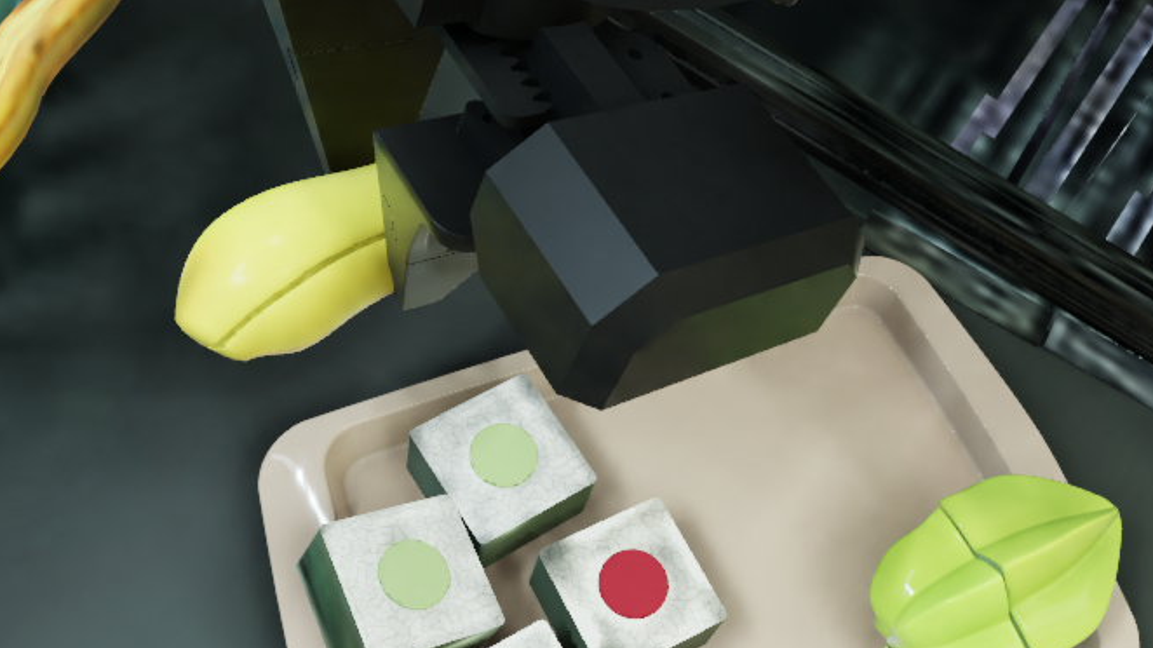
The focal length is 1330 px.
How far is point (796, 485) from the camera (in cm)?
39.2
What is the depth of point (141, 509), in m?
0.353
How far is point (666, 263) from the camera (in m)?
0.204
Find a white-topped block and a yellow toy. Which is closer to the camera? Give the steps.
White-topped block: pixel (504, 443), depth ≈ 35.5 cm
Yellow toy: pixel (269, 297), depth ≈ 27.8 cm
Depths: 27.8 < 35.5
Closer to the camera: yellow toy
